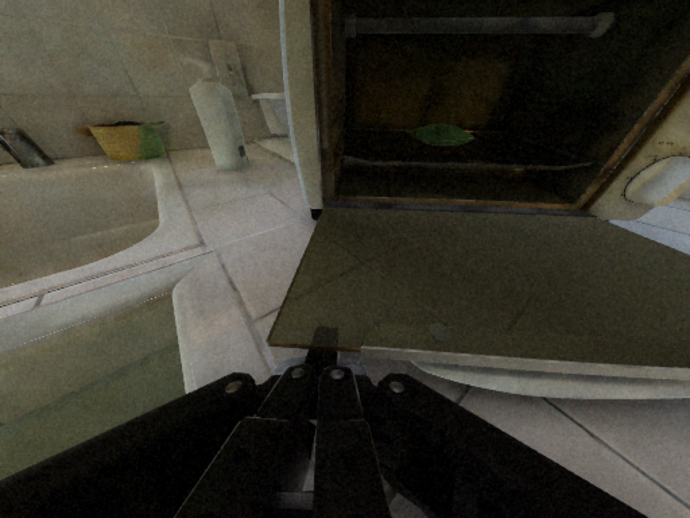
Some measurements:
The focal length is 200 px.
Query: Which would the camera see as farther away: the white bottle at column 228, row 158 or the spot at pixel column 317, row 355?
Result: the white bottle at column 228, row 158
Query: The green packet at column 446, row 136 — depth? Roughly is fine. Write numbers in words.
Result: twenty-two centimetres
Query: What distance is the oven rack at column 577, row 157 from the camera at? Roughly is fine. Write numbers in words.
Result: twenty-one centimetres
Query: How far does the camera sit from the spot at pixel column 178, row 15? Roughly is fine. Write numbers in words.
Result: forty-six centimetres
